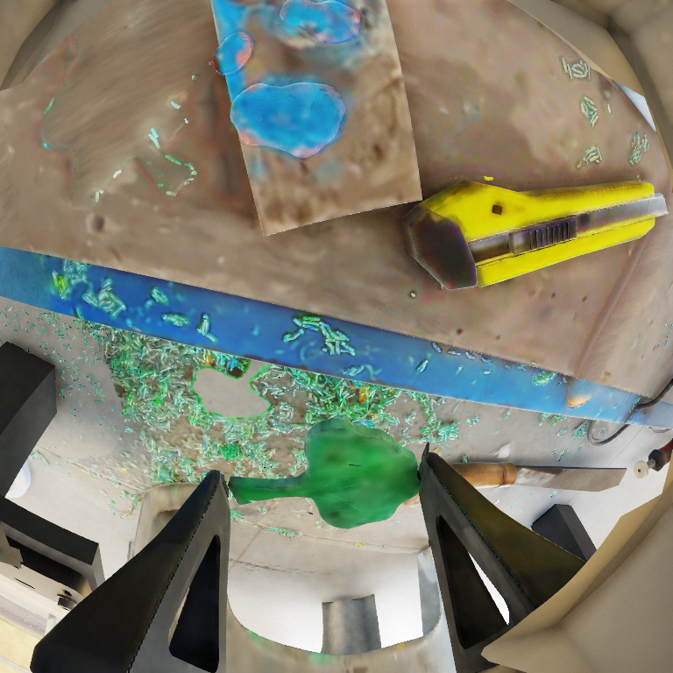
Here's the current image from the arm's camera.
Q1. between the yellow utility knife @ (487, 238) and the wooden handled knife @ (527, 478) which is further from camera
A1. The wooden handled knife is more distant.

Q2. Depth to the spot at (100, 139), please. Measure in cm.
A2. Depth: 9.7 cm.

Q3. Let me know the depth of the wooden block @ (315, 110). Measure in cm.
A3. Looks like 8.6 cm.

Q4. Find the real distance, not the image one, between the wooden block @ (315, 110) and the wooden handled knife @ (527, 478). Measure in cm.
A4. About 34.8 cm.

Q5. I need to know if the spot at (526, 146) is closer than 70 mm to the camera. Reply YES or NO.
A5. NO

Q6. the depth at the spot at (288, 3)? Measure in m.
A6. 0.068 m or so.

